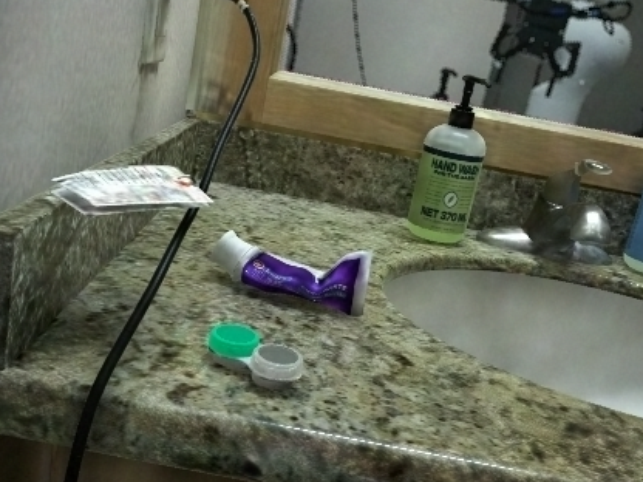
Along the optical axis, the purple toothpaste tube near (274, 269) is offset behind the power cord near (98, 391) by twenty centimetres.
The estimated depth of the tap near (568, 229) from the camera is eighty-one centimetres.
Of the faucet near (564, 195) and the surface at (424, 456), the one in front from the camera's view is the surface at (424, 456).
